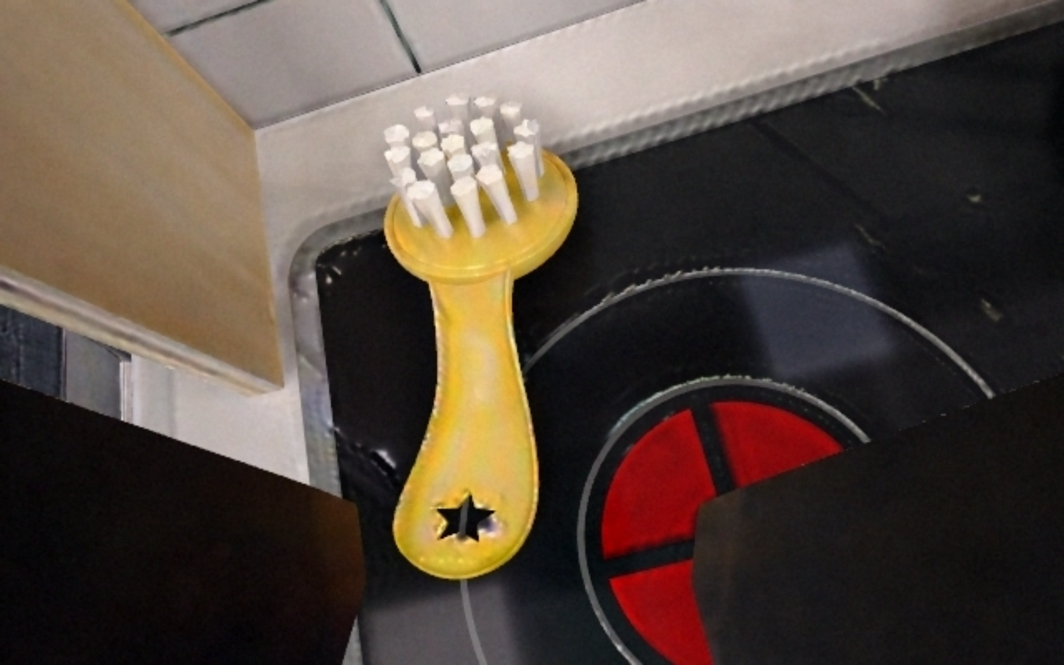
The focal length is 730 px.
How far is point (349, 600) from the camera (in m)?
0.080
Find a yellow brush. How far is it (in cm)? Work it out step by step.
Pixel: (481, 416)
Edge pixels: (480, 93), (480, 574)
Size in the image = 574 − 93 = 481 px
Physical size ≈ 9.7 cm
Distance = focal length × physical size ÷ size in the image = 730 × 9.7 ÷ 481 = 14.7 cm
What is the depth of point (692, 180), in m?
0.161
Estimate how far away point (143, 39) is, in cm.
15.3
